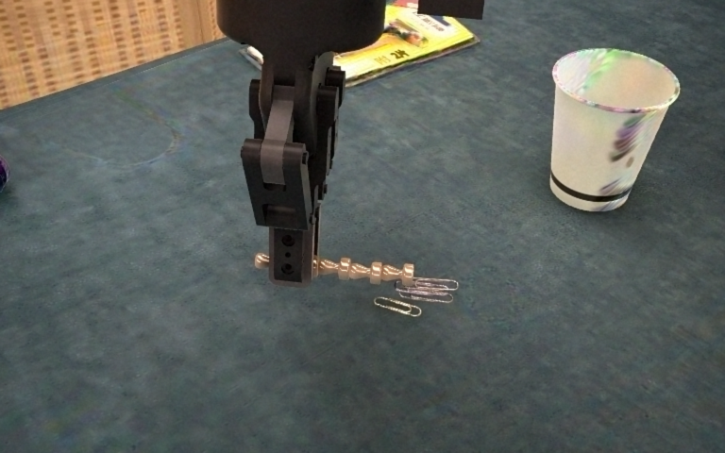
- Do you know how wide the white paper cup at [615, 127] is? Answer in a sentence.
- From the image, the width of the white paper cup at [615, 127] is estimated at 64mm.
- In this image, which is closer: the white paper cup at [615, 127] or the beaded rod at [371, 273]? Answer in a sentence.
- Of the beaded rod at [371, 273] and the white paper cup at [615, 127], the one nearer the lens is the beaded rod.
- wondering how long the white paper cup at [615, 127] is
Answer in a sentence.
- Judging from the image, the white paper cup at [615, 127] is about 106mm long.
